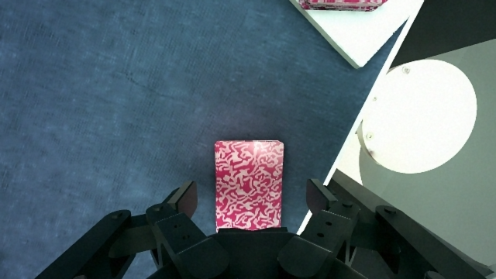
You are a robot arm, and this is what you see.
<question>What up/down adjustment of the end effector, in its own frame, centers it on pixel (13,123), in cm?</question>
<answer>Up by 5.1 centimeters</answer>
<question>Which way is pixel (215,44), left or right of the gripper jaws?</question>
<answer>Left</answer>
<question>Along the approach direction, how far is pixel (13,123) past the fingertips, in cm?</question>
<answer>2.1 centimeters</answer>
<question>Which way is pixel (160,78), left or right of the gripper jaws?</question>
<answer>Left</answer>
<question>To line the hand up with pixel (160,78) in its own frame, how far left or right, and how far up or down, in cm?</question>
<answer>Left by 7.8 centimeters / up by 8.9 centimeters</answer>
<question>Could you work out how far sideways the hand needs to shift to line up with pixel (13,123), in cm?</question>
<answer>Left by 21.0 centimeters</answer>
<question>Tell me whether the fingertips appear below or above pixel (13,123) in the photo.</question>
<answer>Below</answer>
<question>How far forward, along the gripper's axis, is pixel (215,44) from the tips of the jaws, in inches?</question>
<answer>0.9 inches</answer>
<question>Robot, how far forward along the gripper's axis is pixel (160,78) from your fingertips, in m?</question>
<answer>0.023 meters</answer>
